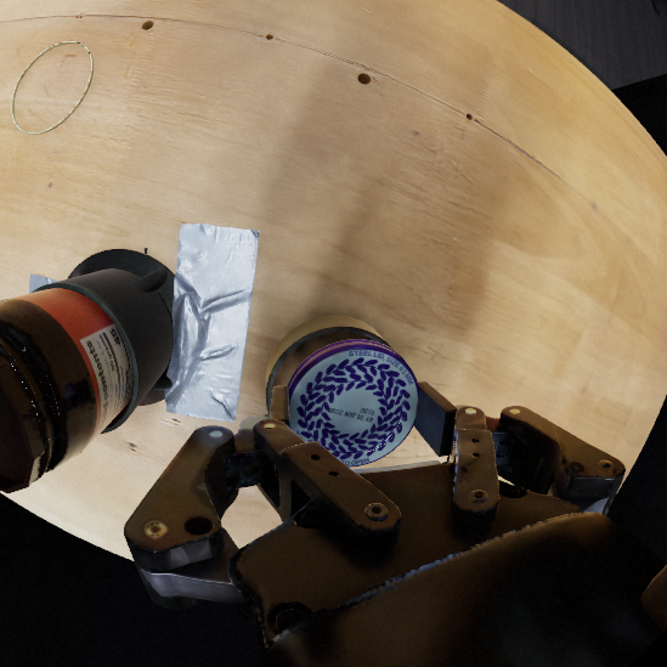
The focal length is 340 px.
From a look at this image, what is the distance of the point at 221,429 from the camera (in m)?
0.110

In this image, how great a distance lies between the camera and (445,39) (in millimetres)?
176

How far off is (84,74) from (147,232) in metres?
0.136

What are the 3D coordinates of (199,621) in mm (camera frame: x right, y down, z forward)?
(-186, 459, 375)

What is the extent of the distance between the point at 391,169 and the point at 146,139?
0.514ft

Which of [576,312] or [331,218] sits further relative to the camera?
[576,312]

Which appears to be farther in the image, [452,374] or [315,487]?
[452,374]

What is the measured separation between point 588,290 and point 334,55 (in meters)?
0.274

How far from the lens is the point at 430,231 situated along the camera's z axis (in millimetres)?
208

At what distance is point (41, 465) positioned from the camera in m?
0.077

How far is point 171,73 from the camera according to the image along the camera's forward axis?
15.5 centimetres

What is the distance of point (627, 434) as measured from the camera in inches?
12.15

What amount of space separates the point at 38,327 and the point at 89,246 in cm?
12.0

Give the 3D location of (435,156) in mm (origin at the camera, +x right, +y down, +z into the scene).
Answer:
(70, -113, 196)

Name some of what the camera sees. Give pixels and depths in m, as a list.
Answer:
- dark container [16, 425]: 0.073 m

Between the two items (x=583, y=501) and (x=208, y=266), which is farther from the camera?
(x=208, y=266)

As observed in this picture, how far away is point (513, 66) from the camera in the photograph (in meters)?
0.187

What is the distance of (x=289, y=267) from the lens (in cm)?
19.9
